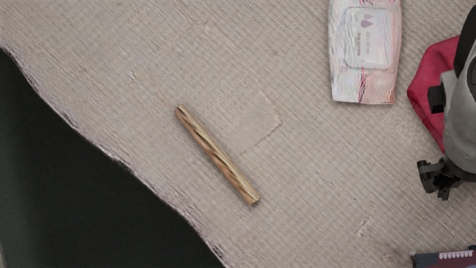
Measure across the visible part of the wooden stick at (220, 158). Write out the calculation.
Physical span ≈ 17.1 cm
Edge pixels: (177, 107), (257, 202)
Span in pixels = √((257 - 177)² + (202 - 107)²) = 124 px
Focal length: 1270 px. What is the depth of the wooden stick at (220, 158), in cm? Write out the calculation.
Distance = focal length · physical span / span in pixels = 1270 · 17.1 / 124 = 175.1 cm
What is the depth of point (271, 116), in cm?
177.0
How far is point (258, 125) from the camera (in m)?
1.768
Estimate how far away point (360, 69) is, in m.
1.759
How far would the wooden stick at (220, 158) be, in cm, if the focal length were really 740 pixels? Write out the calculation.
Distance = focal length · physical span / span in pixels = 740 · 17.1 / 124 = 102.0 cm
